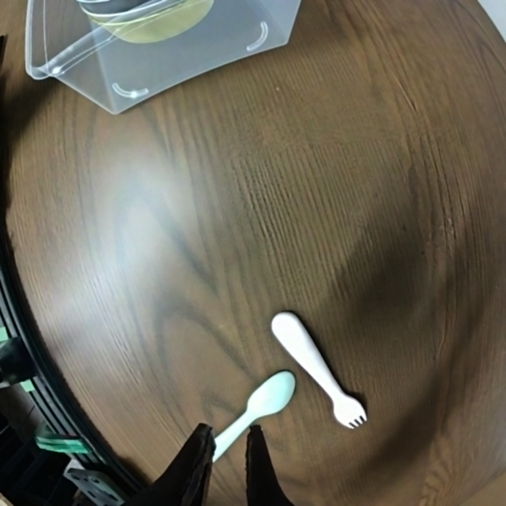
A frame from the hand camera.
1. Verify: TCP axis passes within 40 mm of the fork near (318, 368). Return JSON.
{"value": false}
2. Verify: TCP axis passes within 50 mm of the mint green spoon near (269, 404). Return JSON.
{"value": false}
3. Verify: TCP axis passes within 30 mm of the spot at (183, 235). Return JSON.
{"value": false}
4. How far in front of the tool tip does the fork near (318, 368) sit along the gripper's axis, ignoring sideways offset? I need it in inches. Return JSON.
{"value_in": 3.8}
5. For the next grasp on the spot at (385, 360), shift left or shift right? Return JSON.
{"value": "right"}
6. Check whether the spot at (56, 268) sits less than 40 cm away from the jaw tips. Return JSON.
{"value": true}
